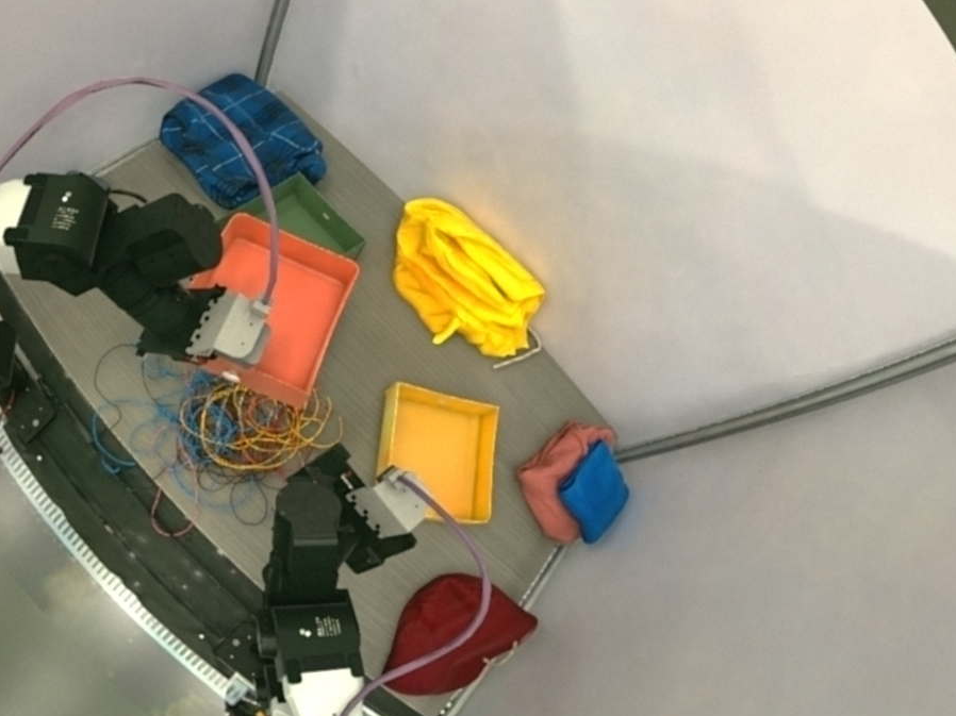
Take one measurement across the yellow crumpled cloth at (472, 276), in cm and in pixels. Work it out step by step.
Actual span ~ 20.0 cm
Endpoints: (427, 326), (501, 246)
Span in pixels = sqrt((501 - 427)**2 + (326 - 246)**2) = 109 px
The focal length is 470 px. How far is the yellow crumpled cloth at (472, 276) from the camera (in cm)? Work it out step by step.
Distance = focal length * actual span / span in pixels = 470 * 20.0 / 109 = 86.2 cm
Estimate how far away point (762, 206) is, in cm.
49.2
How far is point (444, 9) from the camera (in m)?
0.552
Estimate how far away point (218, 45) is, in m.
0.666
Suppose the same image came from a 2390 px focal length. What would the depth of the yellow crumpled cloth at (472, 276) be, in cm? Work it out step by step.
Distance = focal length * actual span / span in pixels = 2390 * 20.0 / 109 = 438.5 cm
